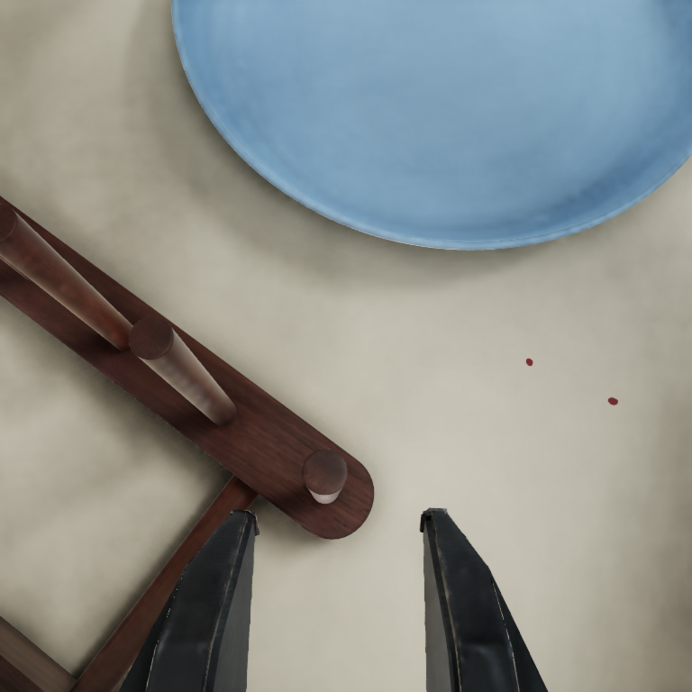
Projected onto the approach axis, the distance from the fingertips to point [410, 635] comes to 3.0cm.
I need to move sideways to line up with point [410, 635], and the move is 2.0cm right.
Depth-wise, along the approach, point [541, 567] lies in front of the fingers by 4.7cm.
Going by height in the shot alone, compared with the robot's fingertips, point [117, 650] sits lower.
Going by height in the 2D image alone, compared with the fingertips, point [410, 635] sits lower.
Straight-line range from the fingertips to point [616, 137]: 19.0cm.
